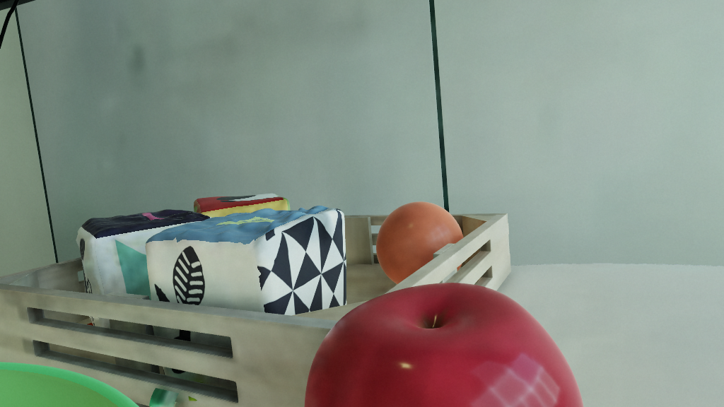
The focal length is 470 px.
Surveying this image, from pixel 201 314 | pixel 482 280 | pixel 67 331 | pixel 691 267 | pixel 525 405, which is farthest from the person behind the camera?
pixel 691 267

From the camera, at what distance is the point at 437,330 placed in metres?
0.118

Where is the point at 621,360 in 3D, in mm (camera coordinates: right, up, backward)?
(136, -82, -248)

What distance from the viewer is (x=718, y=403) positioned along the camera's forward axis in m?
0.203

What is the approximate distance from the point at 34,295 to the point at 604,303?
36.7cm

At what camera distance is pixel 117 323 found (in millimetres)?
260

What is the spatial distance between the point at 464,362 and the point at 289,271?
0.134 metres

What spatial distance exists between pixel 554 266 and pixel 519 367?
35.8cm

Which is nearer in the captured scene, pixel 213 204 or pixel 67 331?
pixel 67 331

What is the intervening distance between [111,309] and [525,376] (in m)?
0.217

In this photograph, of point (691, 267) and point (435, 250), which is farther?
point (691, 267)

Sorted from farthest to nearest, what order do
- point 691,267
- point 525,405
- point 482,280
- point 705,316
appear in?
1. point 691,267
2. point 482,280
3. point 705,316
4. point 525,405

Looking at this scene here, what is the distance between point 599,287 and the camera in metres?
0.368

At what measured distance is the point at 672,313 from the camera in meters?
0.305

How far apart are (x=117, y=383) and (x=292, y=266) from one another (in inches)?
4.70

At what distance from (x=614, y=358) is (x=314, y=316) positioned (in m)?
0.167

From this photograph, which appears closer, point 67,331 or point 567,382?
point 567,382

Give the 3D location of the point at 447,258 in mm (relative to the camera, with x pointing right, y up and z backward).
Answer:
(50, -32, -275)

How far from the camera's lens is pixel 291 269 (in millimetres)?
227

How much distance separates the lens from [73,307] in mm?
262

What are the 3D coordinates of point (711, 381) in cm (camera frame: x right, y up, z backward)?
(16.3, -8.3, -22.1)

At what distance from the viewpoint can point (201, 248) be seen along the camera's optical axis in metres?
0.226

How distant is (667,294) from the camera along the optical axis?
340 mm
